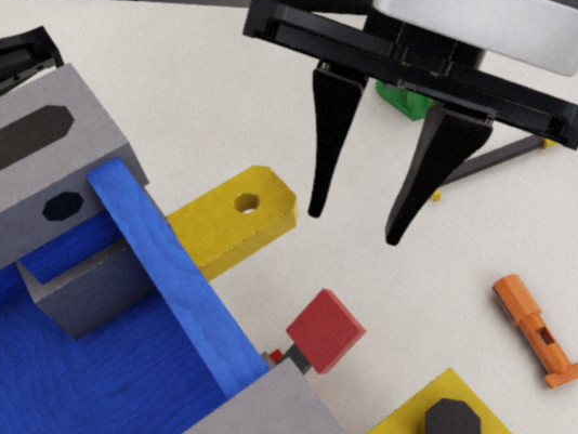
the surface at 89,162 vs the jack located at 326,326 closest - the surface at 89,162
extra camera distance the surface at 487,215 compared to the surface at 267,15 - 7 in
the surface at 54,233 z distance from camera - 9 in
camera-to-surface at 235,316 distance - 16 in
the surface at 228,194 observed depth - 13 in
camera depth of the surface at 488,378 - 15 in
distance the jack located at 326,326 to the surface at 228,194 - 4 in
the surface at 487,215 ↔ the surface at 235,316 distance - 8 in
